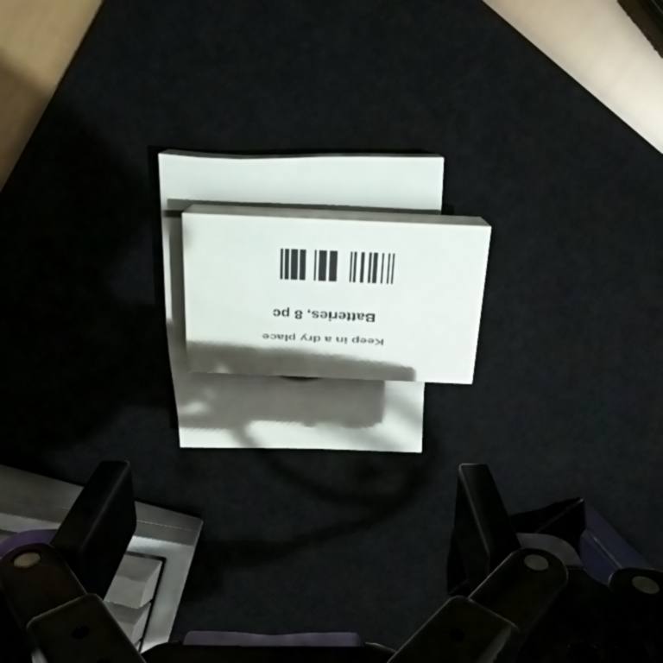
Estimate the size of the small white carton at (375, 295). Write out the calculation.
Physical size ~ 8.7 cm
Opposite edges: (184, 287), (482, 300)
Size in the image = sqrt((482 - 184)**2 + (300 - 287)**2) = 298 px
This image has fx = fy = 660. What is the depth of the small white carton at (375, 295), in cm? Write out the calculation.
Distance = focal length * physical size / size in the image = 660 * 8.7 / 298 = 19.3 cm
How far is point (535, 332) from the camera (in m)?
0.225
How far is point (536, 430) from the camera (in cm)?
23.8
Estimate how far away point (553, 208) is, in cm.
21.1
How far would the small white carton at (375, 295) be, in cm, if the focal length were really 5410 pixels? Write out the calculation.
Distance = focal length * physical size / size in the image = 5410 * 8.7 / 298 = 157.9 cm
